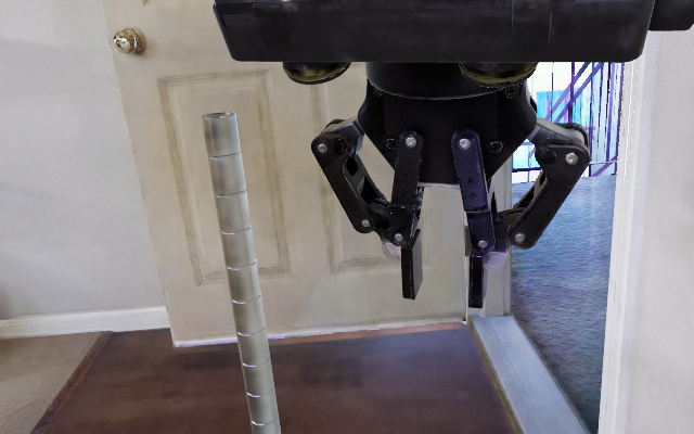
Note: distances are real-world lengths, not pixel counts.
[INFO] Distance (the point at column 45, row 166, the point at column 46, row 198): 10cm.
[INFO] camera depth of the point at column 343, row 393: 153cm.
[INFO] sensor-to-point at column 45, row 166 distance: 179cm.
